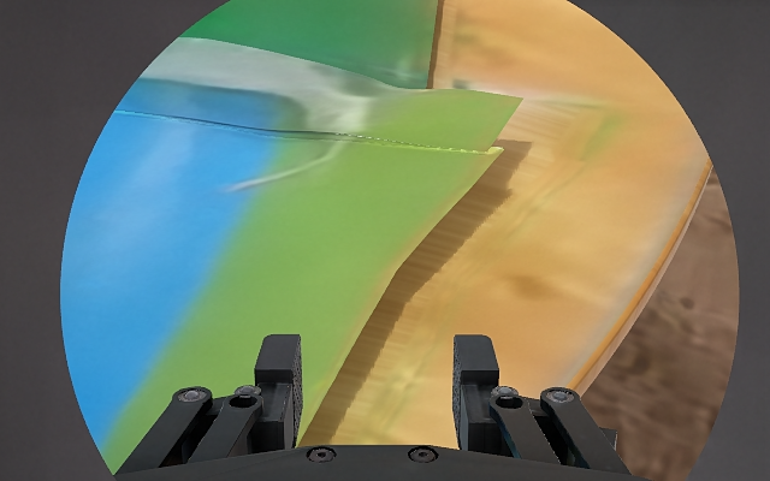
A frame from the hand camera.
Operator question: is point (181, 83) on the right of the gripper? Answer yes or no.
No

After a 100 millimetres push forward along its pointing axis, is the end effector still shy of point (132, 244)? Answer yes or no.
Yes

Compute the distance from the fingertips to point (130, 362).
190 millimetres

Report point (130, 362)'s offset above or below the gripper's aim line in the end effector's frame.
66 millimetres down

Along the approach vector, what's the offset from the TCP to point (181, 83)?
257 millimetres

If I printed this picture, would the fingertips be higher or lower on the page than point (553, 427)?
Higher

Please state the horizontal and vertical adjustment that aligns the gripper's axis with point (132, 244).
106 millimetres to the left and 31 millimetres down

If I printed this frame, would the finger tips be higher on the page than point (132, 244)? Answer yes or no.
No

